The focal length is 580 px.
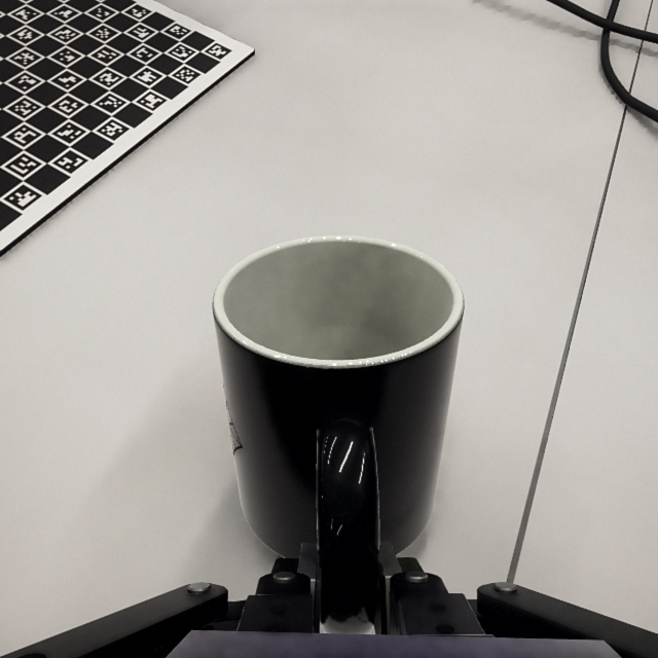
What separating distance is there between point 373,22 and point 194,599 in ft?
1.65

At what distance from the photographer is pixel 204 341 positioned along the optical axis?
0.990 ft

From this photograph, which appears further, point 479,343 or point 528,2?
point 528,2

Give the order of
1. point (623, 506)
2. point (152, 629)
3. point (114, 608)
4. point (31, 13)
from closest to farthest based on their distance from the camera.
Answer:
point (152, 629) → point (114, 608) → point (623, 506) → point (31, 13)

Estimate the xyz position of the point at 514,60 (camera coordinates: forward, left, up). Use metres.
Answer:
(0.467, -0.151, 0.218)

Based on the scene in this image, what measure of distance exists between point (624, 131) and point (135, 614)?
1.445ft

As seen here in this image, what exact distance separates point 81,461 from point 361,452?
0.17 meters

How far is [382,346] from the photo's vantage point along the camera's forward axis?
24.2 centimetres

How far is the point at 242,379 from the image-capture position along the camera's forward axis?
0.17m

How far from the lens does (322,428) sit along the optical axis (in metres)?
0.15

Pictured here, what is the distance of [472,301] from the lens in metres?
0.32

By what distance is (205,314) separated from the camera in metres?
0.31

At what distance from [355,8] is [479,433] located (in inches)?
16.28

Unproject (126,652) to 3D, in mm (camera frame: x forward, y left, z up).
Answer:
(99, 35, -56)

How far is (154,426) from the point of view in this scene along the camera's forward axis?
0.896ft

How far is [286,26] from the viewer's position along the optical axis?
0.49 m

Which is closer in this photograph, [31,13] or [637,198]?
[637,198]
